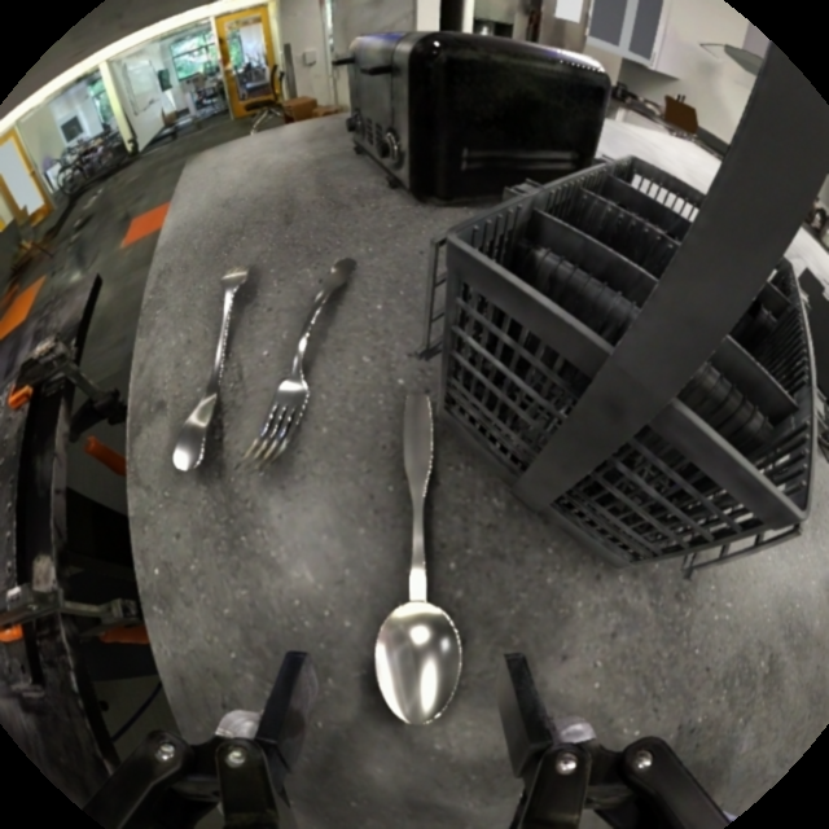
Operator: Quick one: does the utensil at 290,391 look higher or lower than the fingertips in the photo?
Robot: In the photo, the utensil at 290,391 appears higher than the fingertips.
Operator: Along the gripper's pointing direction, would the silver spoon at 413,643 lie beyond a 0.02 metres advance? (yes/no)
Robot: Yes
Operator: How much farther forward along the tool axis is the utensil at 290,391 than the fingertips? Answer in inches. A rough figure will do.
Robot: 5 inches or so.
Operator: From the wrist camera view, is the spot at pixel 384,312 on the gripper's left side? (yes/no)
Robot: Yes
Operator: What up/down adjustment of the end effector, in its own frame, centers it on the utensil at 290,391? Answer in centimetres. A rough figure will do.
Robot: Go 8 centimetres up.
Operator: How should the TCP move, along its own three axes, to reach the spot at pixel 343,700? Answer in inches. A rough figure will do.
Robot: Move the gripper 1 inch to the left, 2 inches down and 1 inch forward.
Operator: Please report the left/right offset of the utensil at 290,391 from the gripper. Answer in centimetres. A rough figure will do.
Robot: Maybe 7 centimetres to the left.
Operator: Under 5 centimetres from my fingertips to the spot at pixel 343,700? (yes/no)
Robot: No
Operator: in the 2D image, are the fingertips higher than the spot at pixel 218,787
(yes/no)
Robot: Yes.
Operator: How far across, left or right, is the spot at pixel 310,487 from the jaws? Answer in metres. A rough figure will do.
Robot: It's 0.05 metres to the left.
